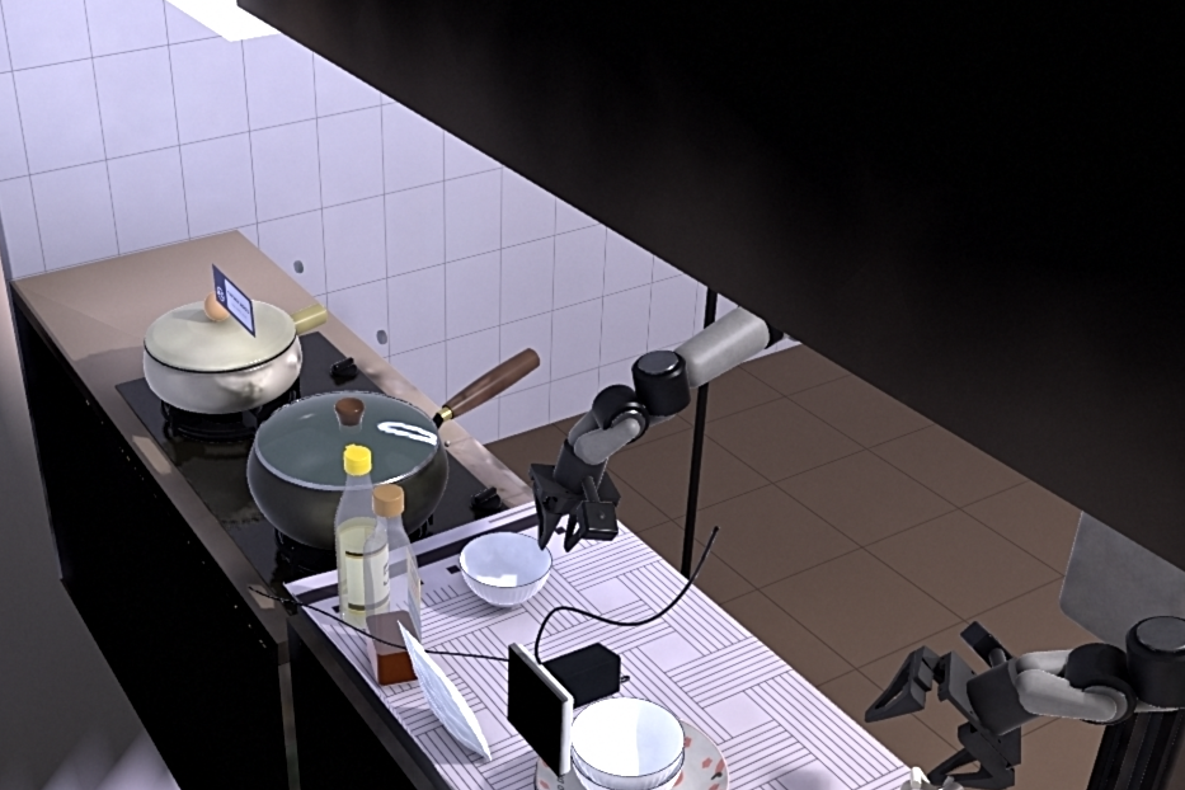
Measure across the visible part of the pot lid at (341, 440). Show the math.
True size ≈ 24.9 cm
Opposite edges: (255, 440), (439, 440)
Size in the image = 439 - 255 = 184 px
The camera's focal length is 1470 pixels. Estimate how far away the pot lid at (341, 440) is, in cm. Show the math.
Distance = focal length × true size / size in the image = 1470 × 24.9 / 184 = 198.9 cm
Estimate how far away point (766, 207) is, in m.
0.812
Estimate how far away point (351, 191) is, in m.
3.136
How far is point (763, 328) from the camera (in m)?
1.759
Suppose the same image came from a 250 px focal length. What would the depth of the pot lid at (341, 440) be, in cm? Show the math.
Distance = focal length × true size / size in the image = 250 × 24.9 / 184 = 33.8 cm
